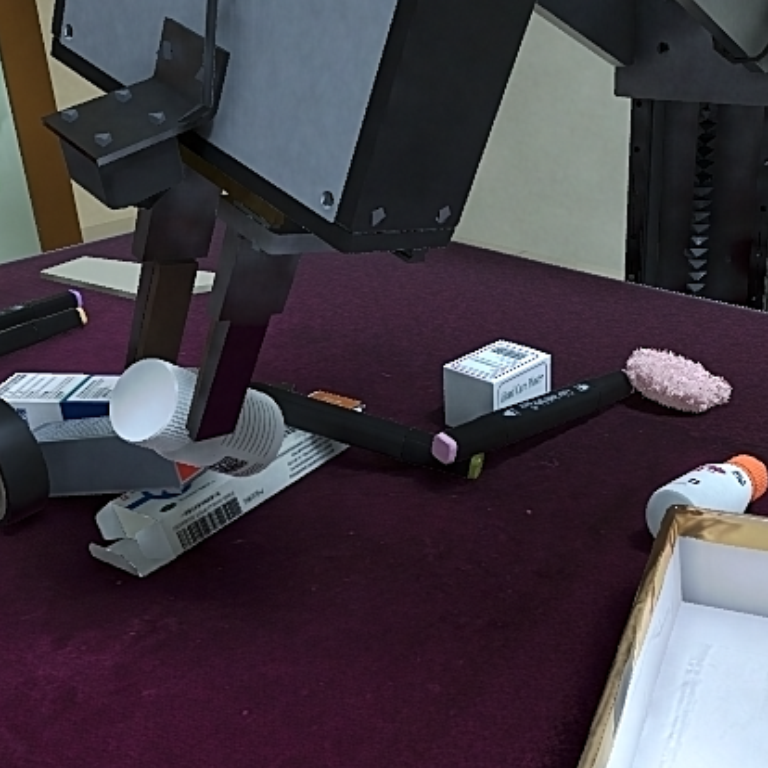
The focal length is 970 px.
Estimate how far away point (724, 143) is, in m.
0.870
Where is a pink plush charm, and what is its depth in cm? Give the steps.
Pixel: (666, 381)
Edges: (627, 363), (726, 399)
Size in the image = sqrt((726 - 627)^2 + (399 - 363)^2) = 105 px
True size: about 5.7 cm
Depth = focal length * true size / size in the image = 970 * 5.7 / 105 = 52.7 cm
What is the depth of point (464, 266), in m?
0.763
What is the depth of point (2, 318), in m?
0.635
